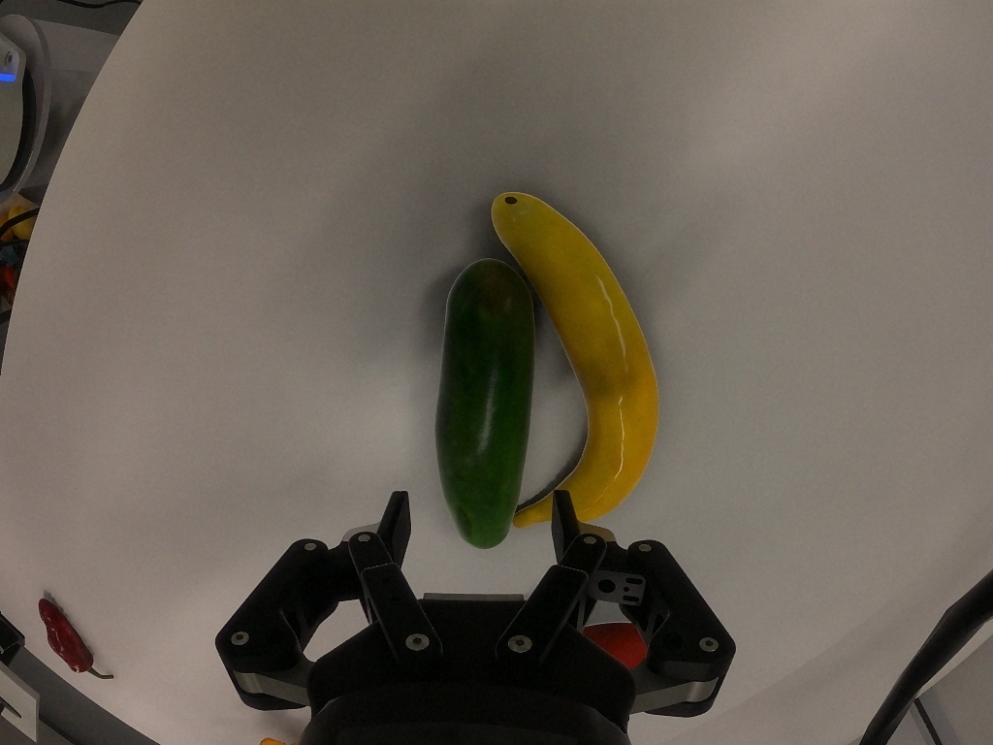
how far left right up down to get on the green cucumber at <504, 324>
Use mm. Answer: right by 10 and up by 75
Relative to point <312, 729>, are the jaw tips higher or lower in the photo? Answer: higher
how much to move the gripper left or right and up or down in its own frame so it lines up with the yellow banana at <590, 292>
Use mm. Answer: right by 47 and up by 90
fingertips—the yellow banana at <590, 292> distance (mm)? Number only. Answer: 103
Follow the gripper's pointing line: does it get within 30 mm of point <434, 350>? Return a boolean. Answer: false
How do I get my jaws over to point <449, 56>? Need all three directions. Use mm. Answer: left by 15, up by 201 and forward by 37
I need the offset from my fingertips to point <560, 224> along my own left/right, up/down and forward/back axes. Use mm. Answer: right by 34, up by 119 and forward by 22
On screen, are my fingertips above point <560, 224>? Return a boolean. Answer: false
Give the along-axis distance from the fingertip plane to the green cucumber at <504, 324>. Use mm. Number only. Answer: 20
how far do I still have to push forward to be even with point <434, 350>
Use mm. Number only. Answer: 59
